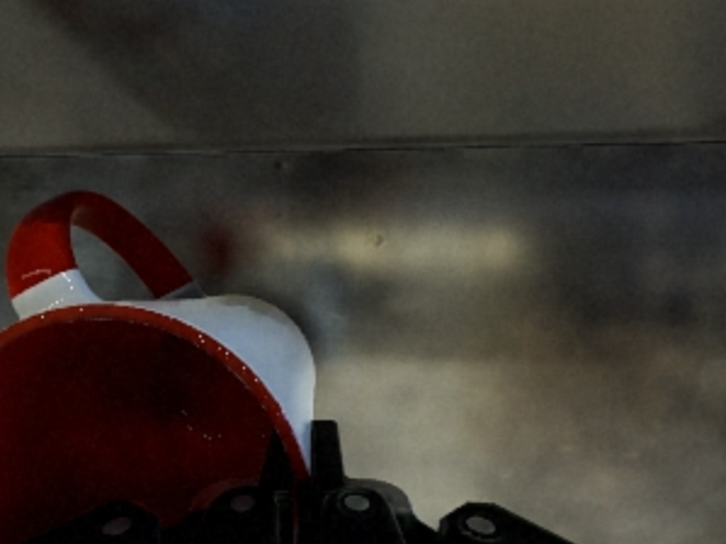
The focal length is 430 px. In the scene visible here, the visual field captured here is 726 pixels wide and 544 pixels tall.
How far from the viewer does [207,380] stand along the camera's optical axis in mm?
182

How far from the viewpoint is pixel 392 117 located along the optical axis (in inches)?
6.14

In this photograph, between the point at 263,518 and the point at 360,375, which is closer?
the point at 263,518

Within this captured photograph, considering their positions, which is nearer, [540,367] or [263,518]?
[263,518]

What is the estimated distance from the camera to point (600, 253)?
0.207 meters

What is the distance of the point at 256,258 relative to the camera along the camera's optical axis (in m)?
0.199

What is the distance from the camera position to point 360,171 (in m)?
0.198

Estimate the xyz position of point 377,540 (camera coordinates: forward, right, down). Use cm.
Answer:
(6.1, 0.1, 3.8)

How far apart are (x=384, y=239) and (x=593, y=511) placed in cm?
16.4

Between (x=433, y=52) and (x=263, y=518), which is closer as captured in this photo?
(x=263, y=518)

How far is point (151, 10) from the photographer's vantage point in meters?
0.082

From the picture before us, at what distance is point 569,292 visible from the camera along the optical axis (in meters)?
0.208

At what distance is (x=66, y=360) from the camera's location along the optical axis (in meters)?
0.111

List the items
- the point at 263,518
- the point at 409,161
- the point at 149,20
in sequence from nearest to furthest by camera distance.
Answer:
the point at 263,518, the point at 149,20, the point at 409,161

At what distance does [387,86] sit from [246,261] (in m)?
0.108

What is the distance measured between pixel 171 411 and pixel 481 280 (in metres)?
0.153

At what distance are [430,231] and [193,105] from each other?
0.116 metres

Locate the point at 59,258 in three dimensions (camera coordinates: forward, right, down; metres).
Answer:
(0.093, -0.073, -0.003)

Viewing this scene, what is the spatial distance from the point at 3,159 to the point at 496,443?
0.277m

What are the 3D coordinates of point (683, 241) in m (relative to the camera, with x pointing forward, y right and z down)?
(0.208, 0.139, -0.013)

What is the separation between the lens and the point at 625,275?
0.209 metres

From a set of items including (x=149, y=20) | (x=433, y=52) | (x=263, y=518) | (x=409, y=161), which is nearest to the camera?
(x=263, y=518)

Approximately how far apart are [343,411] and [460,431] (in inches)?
2.23
